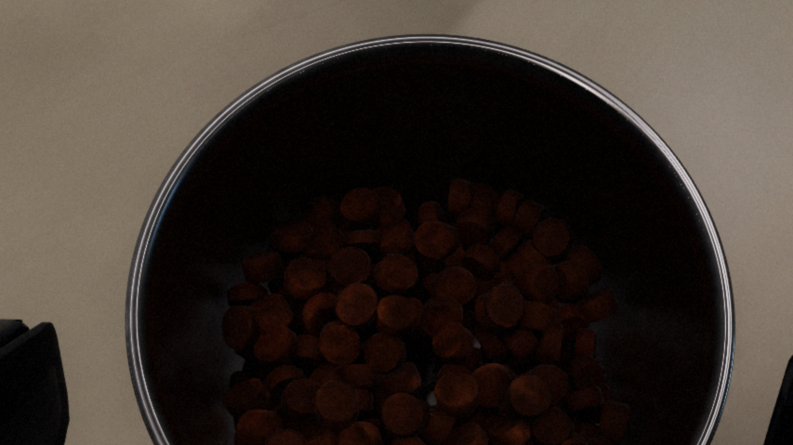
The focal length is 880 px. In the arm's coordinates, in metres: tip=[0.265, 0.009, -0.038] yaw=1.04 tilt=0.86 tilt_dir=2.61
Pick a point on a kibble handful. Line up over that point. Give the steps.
Kibble handful: pixel (476, 257)
Going straight down, the gripper lands at: (417, 423)
Gap right in the image ≈ 0.010 m
Gap up in the image ≈ 0.030 m
Image right, in the arm's axes = (cos(yaw), sin(yaw)) = (cos(1.04), sin(1.04)) = (0.506, 0.862)
Image up, in the arm's axes = (-sin(yaw), cos(yaw)) = (-0.862, 0.506)
Move = gap right * image right + gap up * image up = 0.010 * (0.506, 0.862) + 0.030 * (-0.862, 0.506) = (-0.021, 0.024) m
Goal = tip + move = (0.265, 0.009) + (-0.021, 0.024) = (0.244, 0.033) m
Distance to move = sqrt((-0.021)^2 + 0.024^2) = 0.032 m
Lined up before moving (within 0.02 m)? 0.032 >= 0.02, so no
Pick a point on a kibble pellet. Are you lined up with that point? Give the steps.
Kibble pellet: pixel (506, 311)
Going straight down, the gripper lands at: (417, 423)
Gap right in the image ≈ 0.014 m
Gap up in the image ≈ 0.019 m
Image right, in the arm's axes = (cos(yaw), sin(yaw)) = (cos(1.04), sin(1.04)) = (0.506, 0.862)
Image up, in the arm's axes = (-sin(yaw), cos(yaw)) = (-0.862, 0.506)
Move = gap right * image right + gap up * image up = 0.014 * (0.506, 0.862) + 0.019 * (-0.862, 0.506) = (-0.009, 0.022) m
Goal = tip + move = (0.265, 0.009) + (-0.009, 0.022) = (0.256, 0.031) m
Distance to move = sqrt((-0.009)^2 + 0.022^2) = 0.024 m
Lined up (within 0.02 m)? 0.024 >= 0.02, so no
